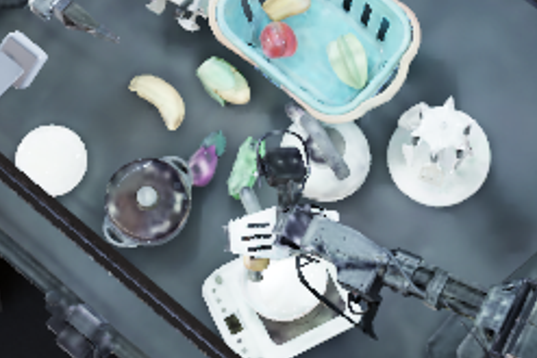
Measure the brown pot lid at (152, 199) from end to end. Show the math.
True size ≈ 11.7 cm
Edge pixels: (104, 199), (191, 199)
Apparent size = 191 - 104 = 87 px
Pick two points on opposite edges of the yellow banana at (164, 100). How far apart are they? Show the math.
True size ≈ 8.5 cm
Edge pixels: (139, 76), (182, 118)
Apparent size = sqrt((182 - 139)^2 + (118 - 76)^2) = 60 px
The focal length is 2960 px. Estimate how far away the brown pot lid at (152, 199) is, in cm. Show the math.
Distance from the camera = focal length * true size / apparent size = 2960 * 11.7 / 87 = 398.1 cm
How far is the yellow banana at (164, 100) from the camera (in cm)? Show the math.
Distance from the camera = focal length * true size / apparent size = 2960 * 8.5 / 60 = 419.3 cm
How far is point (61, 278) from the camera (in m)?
4.07
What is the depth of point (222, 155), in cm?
408.3
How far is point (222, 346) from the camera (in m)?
2.73
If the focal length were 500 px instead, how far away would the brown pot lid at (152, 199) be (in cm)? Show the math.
Distance from the camera = focal length * true size / apparent size = 500 * 11.7 / 87 = 67.2 cm
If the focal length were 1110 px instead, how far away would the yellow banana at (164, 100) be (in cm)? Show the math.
Distance from the camera = focal length * true size / apparent size = 1110 * 8.5 / 60 = 157.2 cm
